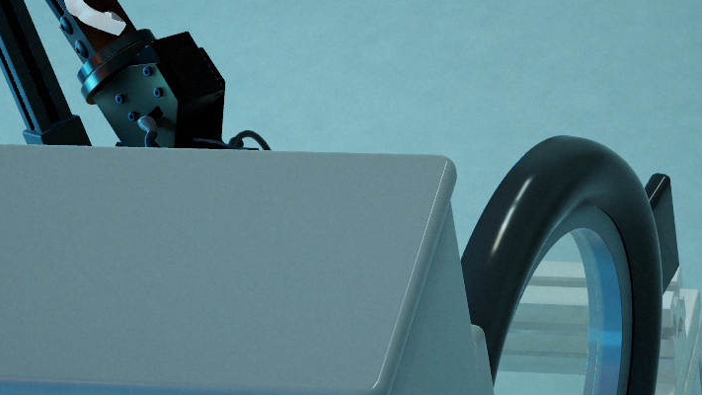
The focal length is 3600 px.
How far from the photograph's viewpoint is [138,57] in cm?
172.2

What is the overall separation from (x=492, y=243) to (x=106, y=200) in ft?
0.783

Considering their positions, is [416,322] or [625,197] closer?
[416,322]

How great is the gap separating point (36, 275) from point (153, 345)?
6.8 centimetres

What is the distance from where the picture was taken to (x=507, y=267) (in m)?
1.572

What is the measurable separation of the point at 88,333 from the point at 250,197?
0.303ft

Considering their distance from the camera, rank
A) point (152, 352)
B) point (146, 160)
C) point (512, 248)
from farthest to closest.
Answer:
point (512, 248)
point (146, 160)
point (152, 352)

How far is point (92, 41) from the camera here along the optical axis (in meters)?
1.735

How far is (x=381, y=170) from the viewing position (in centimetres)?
138.8

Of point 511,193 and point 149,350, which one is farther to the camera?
point 511,193

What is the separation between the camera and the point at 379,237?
1.356 m

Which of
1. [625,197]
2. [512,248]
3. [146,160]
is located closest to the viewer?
[146,160]

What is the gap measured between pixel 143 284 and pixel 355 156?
103mm

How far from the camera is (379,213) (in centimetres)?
136.7

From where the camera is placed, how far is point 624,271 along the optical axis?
172.4cm

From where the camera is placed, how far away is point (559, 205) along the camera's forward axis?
1605 millimetres

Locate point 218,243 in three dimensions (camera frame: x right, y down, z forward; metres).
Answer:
(-0.050, 0.017, 1.367)

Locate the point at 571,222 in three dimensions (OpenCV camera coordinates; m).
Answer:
(0.101, 0.012, 1.647)

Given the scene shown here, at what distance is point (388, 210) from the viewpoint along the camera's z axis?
136.8 centimetres

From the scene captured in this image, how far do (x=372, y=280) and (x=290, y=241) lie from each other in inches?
1.67

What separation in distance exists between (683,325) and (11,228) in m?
0.720

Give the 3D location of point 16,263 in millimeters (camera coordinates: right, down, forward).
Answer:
(-128, 25, 1376)

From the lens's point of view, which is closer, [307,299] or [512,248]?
[307,299]
